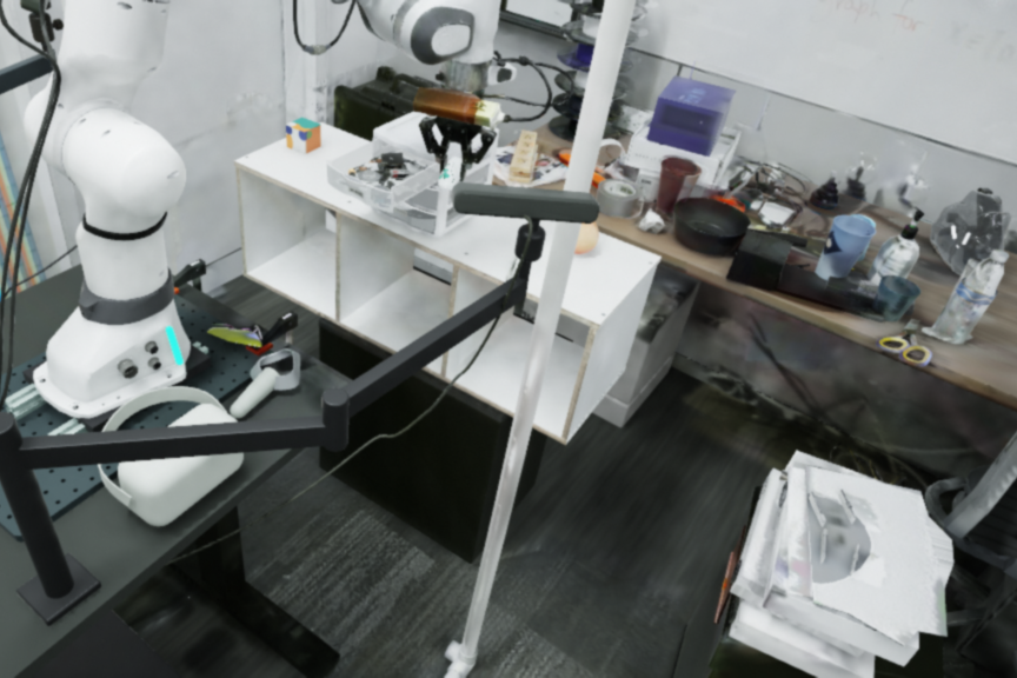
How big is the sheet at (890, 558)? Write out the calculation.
Actual span ~ 25.8 cm
Endpoints: (787, 550), (953, 563)
Span in the image = sqrt((953 - 787)**2 + (563 - 550)**2) = 167 px
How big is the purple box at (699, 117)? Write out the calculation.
Actual span ~ 17.5 cm
Endpoints: (655, 105), (724, 124)
Span in the image = sqrt((724 - 655)**2 + (124 - 105)**2) = 72 px
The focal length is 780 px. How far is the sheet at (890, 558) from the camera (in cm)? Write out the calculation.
Distance = focal length * actual span / span in the image = 780 * 25.8 / 167 = 120.5 cm
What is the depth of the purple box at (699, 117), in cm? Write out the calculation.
Distance = focal length * actual span / span in the image = 780 * 17.5 / 72 = 189.6 cm
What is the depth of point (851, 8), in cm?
186.6
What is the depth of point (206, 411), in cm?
103.5
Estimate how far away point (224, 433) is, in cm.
79.5
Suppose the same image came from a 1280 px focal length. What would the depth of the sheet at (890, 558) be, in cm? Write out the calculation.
Distance = focal length * actual span / span in the image = 1280 * 25.8 / 167 = 197.7 cm
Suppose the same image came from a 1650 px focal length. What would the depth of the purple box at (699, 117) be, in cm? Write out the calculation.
Distance = focal length * actual span / span in the image = 1650 * 17.5 / 72 = 401.0 cm
